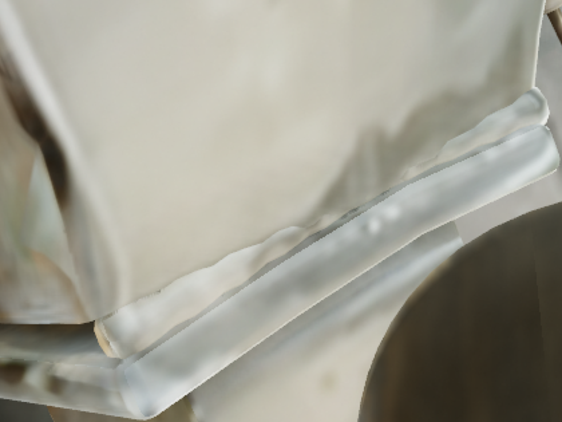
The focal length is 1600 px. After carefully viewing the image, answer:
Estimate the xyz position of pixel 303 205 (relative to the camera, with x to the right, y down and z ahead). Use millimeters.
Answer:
(3, -1, 243)

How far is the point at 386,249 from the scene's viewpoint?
251 mm

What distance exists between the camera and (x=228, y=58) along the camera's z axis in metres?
0.219

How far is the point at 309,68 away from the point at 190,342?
0.141 ft

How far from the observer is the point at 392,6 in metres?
0.233

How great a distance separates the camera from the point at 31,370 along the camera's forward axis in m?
0.252

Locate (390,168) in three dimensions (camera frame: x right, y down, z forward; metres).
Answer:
(0.017, -0.007, 0.251)

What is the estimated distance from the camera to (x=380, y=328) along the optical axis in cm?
27.3

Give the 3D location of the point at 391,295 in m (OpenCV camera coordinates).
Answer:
(0.019, 0.014, 0.274)

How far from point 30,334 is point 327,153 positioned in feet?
0.200

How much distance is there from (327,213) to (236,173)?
2.2 centimetres

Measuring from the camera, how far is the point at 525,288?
9.6 centimetres

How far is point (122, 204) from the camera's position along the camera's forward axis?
0.726ft

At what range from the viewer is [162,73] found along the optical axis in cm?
21.4

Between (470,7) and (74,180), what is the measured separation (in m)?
0.070

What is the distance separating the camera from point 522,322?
9.4 cm
